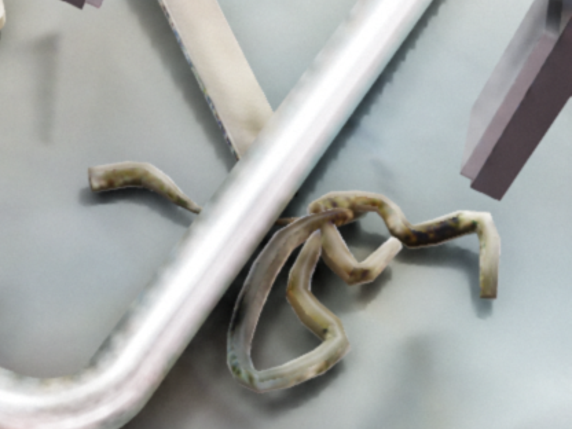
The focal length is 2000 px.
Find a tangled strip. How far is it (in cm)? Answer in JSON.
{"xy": [261, 278], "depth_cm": 43.0}
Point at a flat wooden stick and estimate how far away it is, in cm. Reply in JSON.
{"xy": [209, 35], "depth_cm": 47.8}
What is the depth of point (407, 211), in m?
0.45
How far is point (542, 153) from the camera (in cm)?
46.7
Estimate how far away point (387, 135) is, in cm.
46.9
